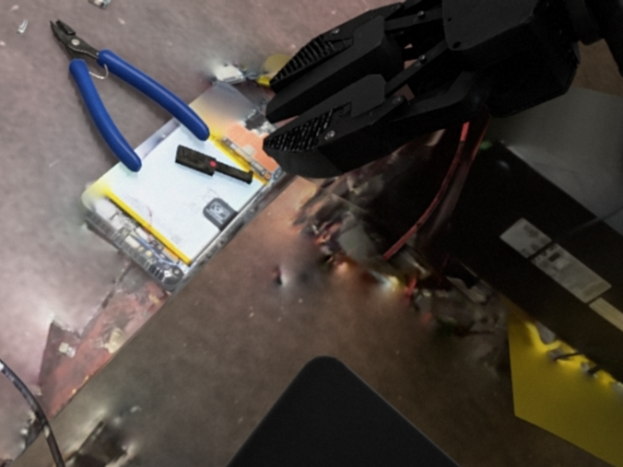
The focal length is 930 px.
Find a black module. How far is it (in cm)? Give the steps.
Pixel: (190, 160)
Opposite edges: (176, 153), (252, 181)
Size in pixels = sqrt((252 - 176)**2 + (181 - 153)**2) = 81 px
Physical size ~ 5.2 cm
Distance from the camera = focal length * physical size / size in pixels = 930 * 5.2 / 81 = 59.7 cm
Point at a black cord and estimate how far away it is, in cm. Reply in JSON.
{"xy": [22, 389], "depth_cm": 45.6}
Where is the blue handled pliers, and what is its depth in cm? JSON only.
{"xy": [194, 123], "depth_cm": 58.2}
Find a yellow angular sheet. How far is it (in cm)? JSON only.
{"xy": [599, 414], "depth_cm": 118.9}
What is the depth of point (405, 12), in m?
0.531
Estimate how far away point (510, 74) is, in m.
0.479
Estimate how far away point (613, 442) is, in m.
1.232
